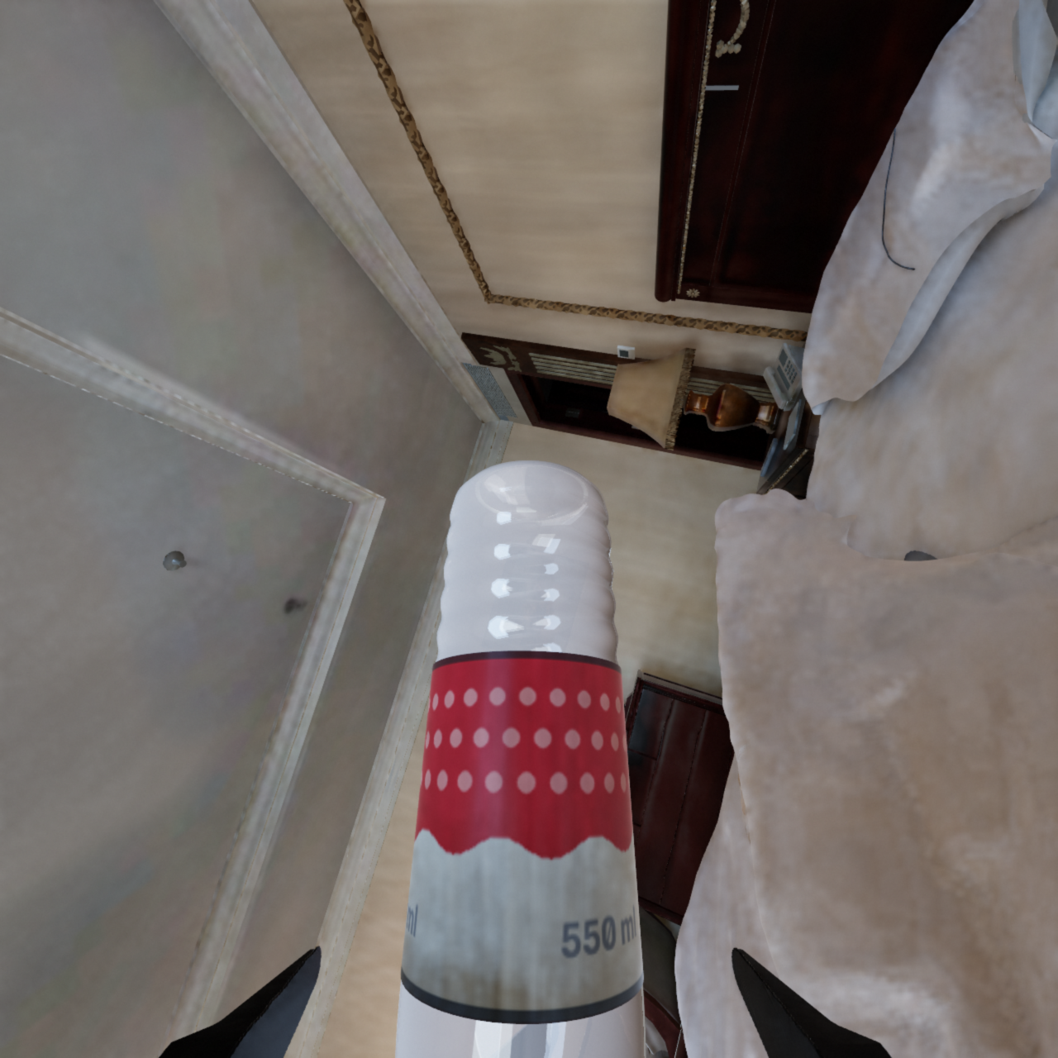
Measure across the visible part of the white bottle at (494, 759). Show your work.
Actual span ≈ 5.9 cm
Edges: (423, 759), (627, 759)
Span in the image = 627 − 423 = 204 px
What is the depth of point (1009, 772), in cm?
26.3
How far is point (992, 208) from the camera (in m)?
0.688
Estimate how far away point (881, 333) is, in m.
0.901
